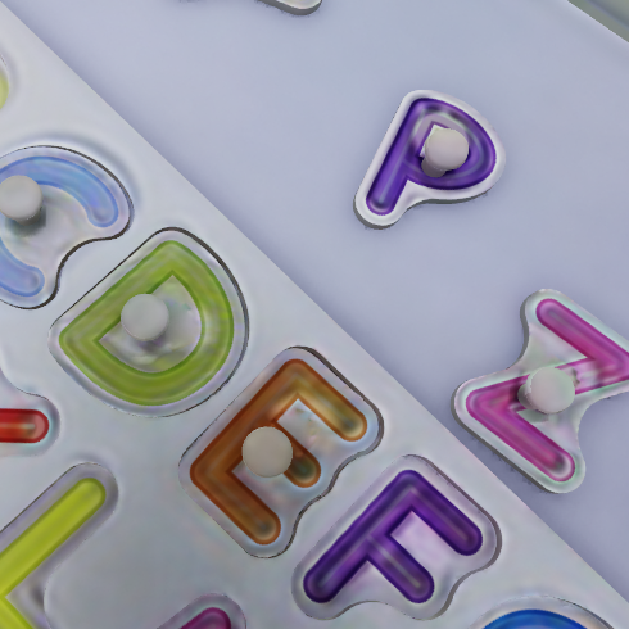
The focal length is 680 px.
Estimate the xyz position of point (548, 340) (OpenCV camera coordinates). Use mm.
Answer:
(57, 7, 182)

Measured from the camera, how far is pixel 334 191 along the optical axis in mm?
187

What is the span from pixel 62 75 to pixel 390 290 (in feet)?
0.340

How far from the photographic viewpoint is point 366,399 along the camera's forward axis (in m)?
0.166

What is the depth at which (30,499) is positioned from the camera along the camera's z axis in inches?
5.60

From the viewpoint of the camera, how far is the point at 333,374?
6.48 inches

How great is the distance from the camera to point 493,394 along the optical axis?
0.175 metres

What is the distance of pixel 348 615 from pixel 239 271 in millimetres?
83

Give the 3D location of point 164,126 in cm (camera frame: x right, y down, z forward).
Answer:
(-4.1, -5.1, 18.3)

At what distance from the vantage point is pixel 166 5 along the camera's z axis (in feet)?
0.635

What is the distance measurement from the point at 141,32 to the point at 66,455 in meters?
0.120

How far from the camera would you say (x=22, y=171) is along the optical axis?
0.538 ft

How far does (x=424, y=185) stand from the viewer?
0.188 m

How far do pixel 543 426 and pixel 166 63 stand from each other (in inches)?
5.43

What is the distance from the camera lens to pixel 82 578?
14.0 cm

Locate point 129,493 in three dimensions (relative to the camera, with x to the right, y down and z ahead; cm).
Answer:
(-4.2, 4.1, 14.7)
